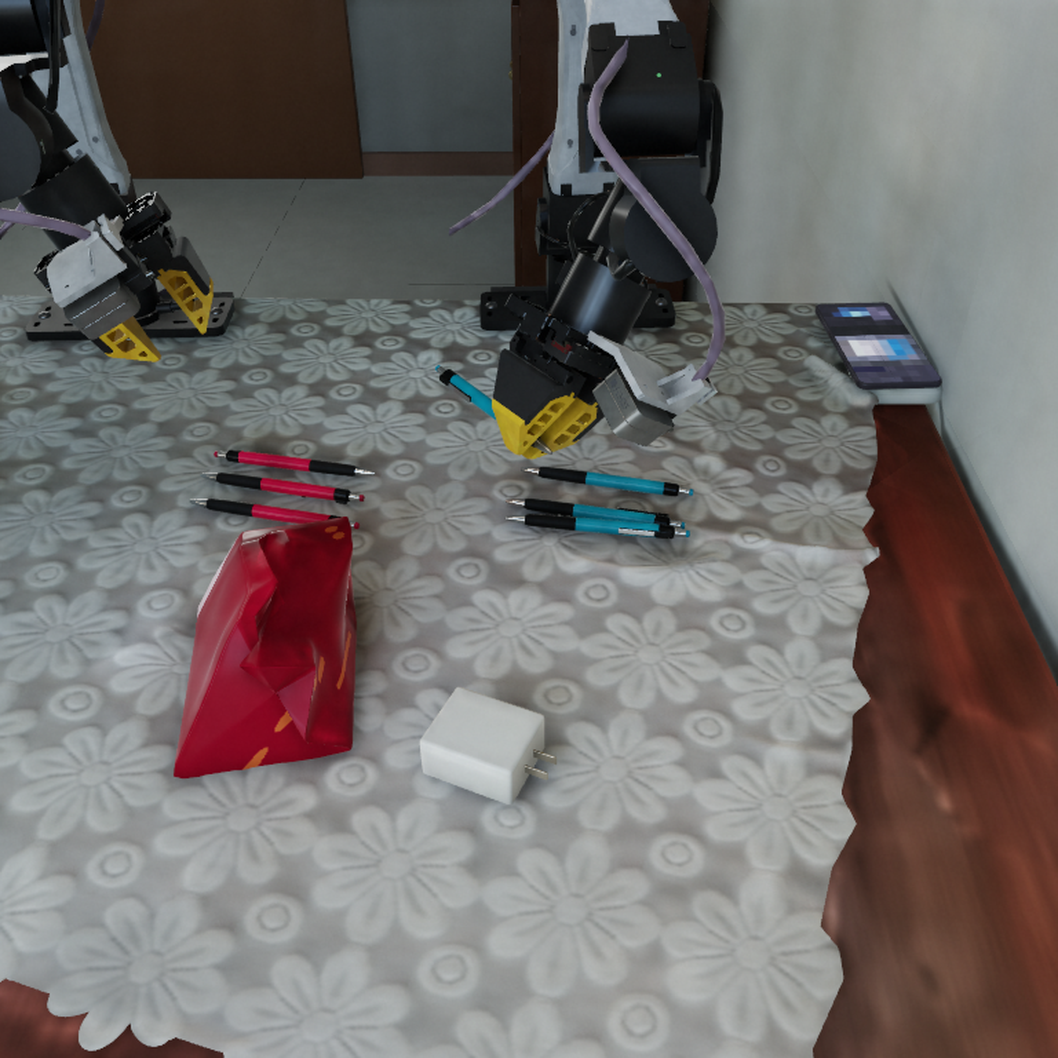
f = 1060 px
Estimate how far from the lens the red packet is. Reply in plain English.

62.6 cm.

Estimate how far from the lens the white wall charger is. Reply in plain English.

61.4 cm.

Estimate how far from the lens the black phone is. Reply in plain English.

99.8 cm.

